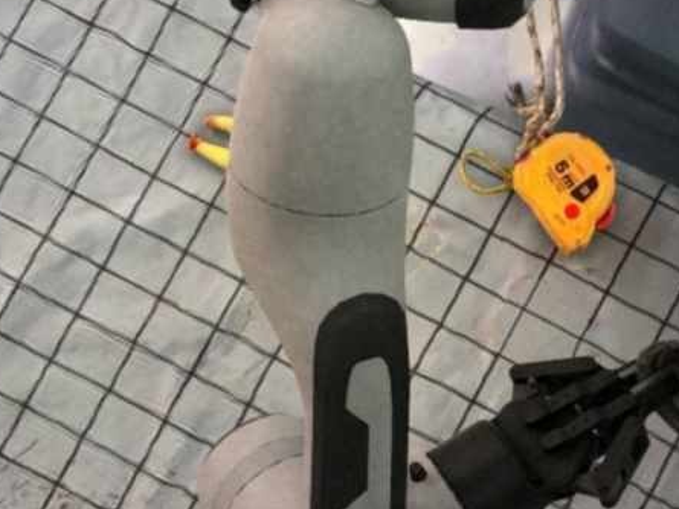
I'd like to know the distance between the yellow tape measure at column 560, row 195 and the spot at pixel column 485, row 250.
Approx. 0.07 m
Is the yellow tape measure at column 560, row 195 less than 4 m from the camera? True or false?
True
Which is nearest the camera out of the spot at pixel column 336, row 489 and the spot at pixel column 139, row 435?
The spot at pixel column 336, row 489
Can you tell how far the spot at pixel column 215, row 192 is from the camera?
Approx. 2.86 m
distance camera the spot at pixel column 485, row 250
Approx. 2.84 m
